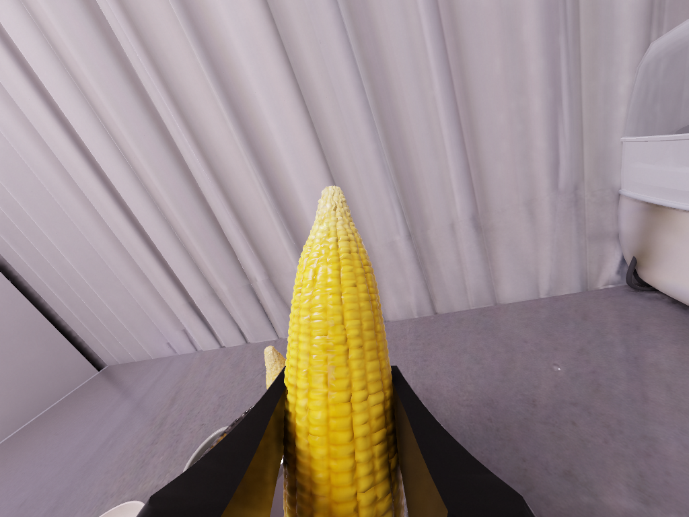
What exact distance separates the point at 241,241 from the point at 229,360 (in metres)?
0.39

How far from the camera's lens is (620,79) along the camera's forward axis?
0.31m

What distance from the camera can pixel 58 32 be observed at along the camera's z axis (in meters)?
0.46

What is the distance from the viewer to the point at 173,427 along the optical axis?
511 millimetres

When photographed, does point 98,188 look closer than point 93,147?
No

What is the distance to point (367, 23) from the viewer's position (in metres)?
0.35

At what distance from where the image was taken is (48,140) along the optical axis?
578mm

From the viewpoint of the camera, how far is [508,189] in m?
0.40

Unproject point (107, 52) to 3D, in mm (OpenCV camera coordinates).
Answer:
(-494, -429, 456)

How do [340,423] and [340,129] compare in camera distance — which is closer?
[340,423]

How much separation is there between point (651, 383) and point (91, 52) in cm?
110.6

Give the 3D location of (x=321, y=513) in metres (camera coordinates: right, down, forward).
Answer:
(-0.008, 0.094, 0.081)

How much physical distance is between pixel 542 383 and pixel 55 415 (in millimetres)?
1442

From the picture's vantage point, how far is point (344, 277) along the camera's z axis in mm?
105

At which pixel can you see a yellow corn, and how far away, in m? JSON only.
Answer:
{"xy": [329, 398], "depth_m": 0.089}

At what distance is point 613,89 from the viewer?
0.32 m

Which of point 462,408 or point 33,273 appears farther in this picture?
point 33,273

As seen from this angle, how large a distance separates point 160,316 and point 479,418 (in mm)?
969
